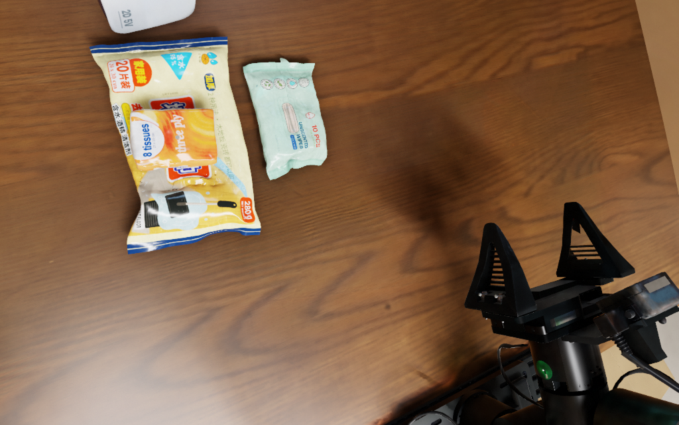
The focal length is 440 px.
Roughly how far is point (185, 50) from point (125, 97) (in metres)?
0.078

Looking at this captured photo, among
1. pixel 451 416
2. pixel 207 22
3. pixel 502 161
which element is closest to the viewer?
pixel 207 22

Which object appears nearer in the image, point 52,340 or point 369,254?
point 52,340

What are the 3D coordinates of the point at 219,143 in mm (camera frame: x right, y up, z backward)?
(-125, 73, -459)

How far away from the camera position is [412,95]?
23.00 inches

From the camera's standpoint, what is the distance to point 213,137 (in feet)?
1.381

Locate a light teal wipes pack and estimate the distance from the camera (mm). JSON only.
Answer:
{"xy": [292, 123], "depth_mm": 496}

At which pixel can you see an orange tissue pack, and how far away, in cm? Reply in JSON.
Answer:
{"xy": [166, 139], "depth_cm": 40.5}

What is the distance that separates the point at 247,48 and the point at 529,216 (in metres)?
0.454

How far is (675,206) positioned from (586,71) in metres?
0.294

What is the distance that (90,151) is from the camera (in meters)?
0.442

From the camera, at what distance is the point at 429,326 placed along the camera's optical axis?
57.3 centimetres

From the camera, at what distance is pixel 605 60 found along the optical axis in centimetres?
72.5

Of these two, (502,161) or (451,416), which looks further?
(502,161)

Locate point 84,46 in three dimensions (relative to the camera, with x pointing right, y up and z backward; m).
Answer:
(-0.259, 0.169, -0.446)

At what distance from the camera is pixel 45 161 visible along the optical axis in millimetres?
427

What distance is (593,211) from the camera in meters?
0.694

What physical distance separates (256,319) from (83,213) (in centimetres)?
20.8

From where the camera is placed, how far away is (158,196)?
419mm
